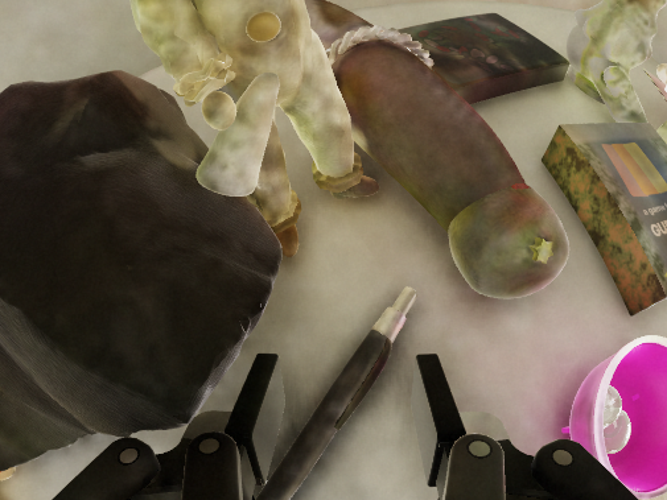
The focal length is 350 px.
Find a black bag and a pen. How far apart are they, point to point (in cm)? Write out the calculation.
Black bag: at (93, 313), depth ≈ 5.1 cm
Pen: at (336, 417), depth ≈ 11.6 cm
Offset across the image ≈ 5.8 cm
Depth offset = 11.6 - 5.1 = 6.5 cm
Total distance = √(offset across the image² + depth offset²) = √(5.8² + 6.5²) = 8.7 cm
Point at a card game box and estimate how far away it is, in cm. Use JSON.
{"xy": [657, 197], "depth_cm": 12.1}
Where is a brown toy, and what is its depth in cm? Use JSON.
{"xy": [518, 232], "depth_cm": 10.3}
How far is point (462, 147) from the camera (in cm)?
11.2
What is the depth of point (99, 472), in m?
0.052
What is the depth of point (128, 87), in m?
0.102
